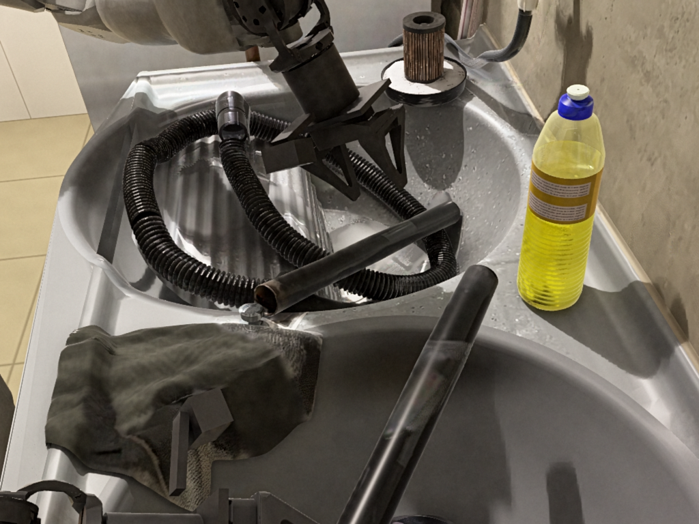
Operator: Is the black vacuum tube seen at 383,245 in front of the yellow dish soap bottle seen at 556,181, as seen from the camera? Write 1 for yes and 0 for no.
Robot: 0
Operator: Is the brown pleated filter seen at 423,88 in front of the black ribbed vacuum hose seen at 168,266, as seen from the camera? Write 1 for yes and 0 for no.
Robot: 0
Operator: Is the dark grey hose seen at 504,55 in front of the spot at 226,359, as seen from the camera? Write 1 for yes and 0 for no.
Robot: 0
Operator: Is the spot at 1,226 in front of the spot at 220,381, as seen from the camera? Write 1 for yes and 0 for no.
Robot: 0
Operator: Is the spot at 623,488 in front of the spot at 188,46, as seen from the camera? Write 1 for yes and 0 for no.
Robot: 1
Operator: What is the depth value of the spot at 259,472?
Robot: Around 71.0 centimeters.
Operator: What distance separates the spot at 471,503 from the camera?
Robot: Around 72.3 centimeters.
